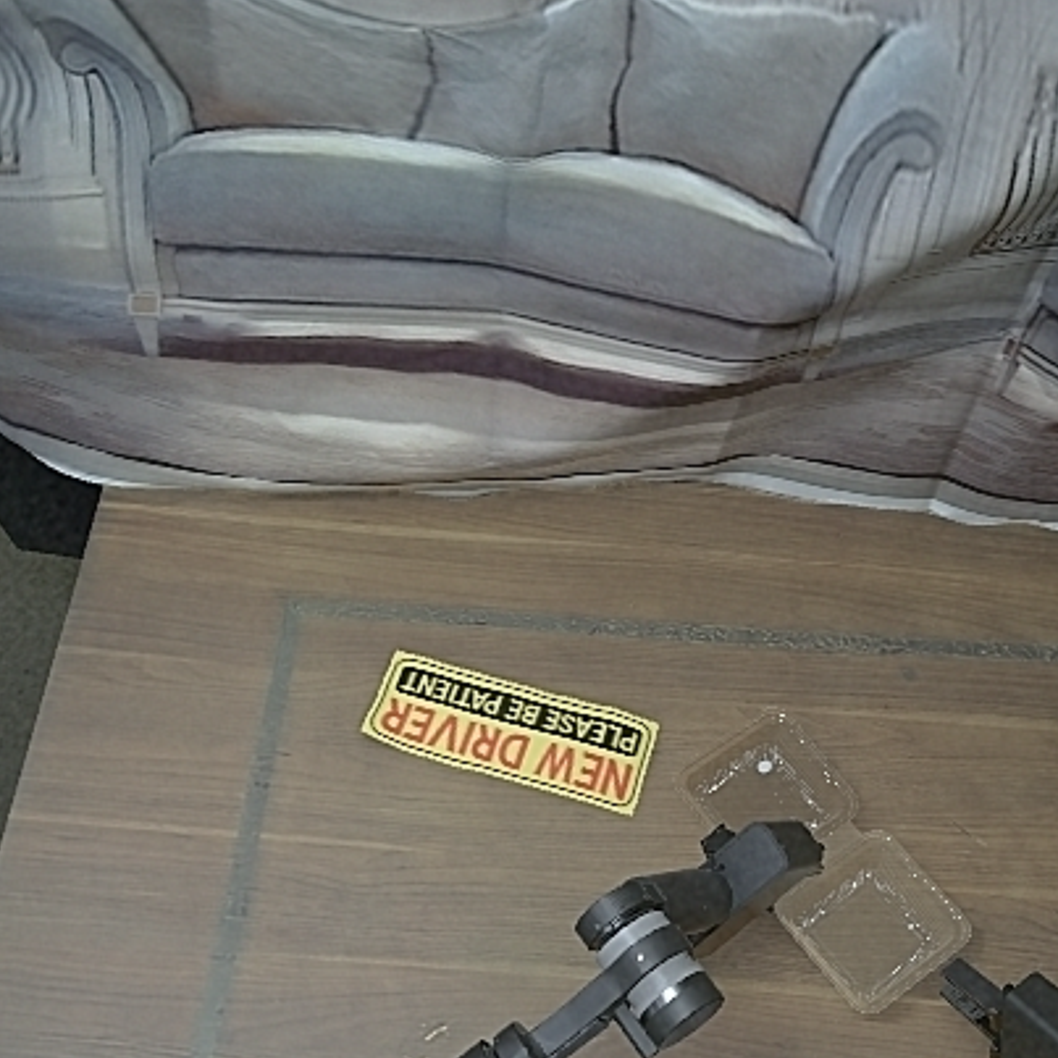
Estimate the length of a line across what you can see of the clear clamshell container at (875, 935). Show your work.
True size: about 27.8 cm
Opposite edges: (722, 735), (919, 978)
Size in the image = sqrt((919 - 722)^2 + (978 - 735)^2) = 313 px
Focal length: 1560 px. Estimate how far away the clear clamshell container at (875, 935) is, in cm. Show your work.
Distance from the camera = focal length * true size / size in the image = 1560 * 27.8 / 313 = 138.6 cm
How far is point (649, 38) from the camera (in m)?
1.213
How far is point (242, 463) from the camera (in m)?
1.543
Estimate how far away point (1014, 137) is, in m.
1.195
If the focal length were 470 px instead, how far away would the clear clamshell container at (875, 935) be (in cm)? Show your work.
Distance from the camera = focal length * true size / size in the image = 470 * 27.8 / 313 = 41.7 cm
